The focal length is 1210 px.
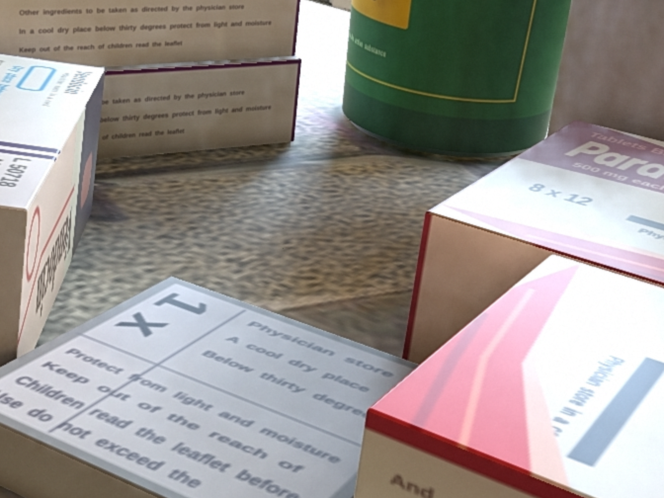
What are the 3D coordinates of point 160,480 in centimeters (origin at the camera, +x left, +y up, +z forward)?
(2.8, -3.7, 19.4)

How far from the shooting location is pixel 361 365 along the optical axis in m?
0.237

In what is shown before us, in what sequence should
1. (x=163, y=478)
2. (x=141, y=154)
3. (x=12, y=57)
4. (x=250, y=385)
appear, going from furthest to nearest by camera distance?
(x=141, y=154) > (x=12, y=57) > (x=250, y=385) > (x=163, y=478)

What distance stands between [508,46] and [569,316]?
195mm

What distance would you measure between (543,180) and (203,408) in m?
0.100

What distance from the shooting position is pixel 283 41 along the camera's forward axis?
1.247 feet

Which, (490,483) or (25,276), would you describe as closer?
(490,483)

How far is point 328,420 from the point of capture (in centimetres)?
21.7

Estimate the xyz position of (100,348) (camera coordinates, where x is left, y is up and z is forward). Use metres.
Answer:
(0.045, -0.019, 0.231)

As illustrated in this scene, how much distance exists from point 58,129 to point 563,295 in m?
0.115

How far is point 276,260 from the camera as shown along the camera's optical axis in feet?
1.012

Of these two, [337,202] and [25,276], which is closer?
[25,276]

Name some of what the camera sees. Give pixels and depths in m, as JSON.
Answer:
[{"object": "medicine package", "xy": [244, 467], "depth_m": 0.200}]

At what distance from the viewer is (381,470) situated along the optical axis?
0.168 metres

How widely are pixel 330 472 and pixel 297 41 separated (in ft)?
1.105

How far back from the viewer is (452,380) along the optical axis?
0.576 ft

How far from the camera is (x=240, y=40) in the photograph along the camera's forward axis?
1.220 ft

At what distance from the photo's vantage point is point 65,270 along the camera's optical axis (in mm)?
283
